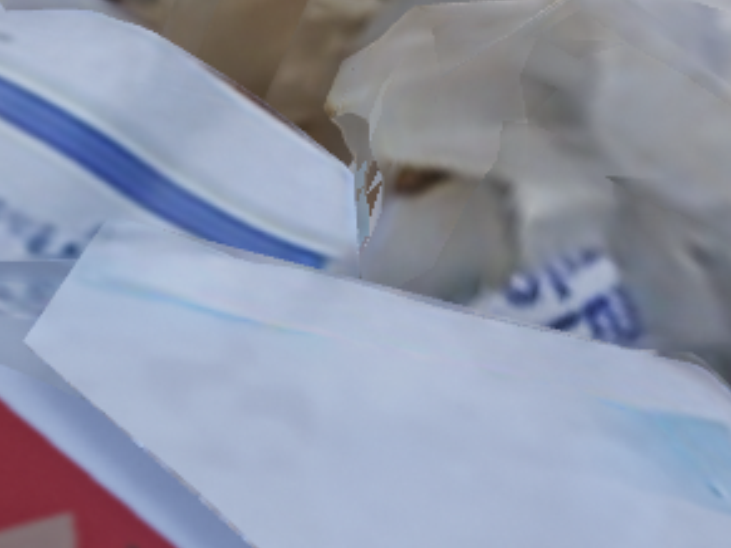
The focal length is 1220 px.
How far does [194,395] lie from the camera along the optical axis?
0.191m

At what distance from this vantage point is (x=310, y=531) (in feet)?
0.570

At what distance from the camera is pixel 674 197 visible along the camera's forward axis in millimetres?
260

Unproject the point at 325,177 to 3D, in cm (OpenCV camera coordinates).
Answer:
(-0.9, -2.2, 27.7)

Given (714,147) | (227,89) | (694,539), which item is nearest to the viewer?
(694,539)

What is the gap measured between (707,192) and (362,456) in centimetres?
10.8

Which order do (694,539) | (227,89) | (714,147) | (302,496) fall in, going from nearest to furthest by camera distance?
(302,496), (694,539), (714,147), (227,89)

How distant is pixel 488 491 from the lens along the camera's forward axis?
0.193m

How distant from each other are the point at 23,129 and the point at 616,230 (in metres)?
0.128

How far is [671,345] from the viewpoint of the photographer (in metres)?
0.269

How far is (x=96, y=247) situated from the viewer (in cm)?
21.1

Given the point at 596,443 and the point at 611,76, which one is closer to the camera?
the point at 596,443

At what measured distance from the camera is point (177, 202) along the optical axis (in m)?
0.258

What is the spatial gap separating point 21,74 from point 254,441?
12.3 centimetres

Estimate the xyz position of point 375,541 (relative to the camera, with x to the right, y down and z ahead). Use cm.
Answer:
(0.1, 3.9, 17.7)

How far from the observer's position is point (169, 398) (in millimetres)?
188

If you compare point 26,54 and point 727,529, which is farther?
point 26,54

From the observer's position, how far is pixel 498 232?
0.852 ft

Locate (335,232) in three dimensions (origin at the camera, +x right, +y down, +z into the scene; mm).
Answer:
(-7, -9, 267)

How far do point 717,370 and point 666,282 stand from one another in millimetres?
25

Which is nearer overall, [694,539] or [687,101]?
[694,539]

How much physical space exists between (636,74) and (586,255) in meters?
0.040

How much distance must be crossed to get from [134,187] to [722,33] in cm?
13.2
